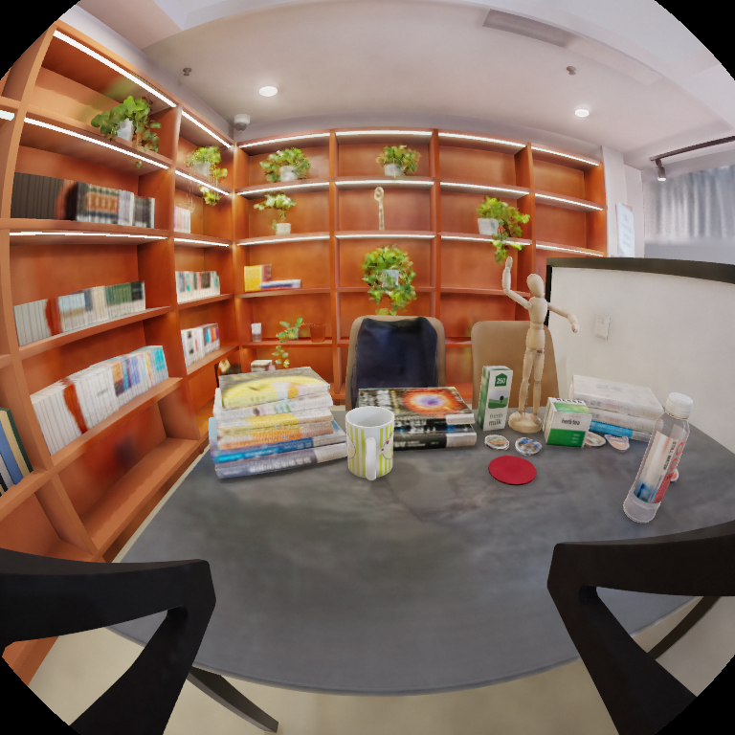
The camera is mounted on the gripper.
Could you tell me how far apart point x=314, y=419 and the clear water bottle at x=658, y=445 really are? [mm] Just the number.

550

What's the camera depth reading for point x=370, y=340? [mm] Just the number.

1217

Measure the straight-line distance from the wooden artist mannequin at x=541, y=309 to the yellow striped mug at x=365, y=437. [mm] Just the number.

413

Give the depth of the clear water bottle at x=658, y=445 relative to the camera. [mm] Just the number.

295

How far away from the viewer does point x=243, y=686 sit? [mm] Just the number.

564

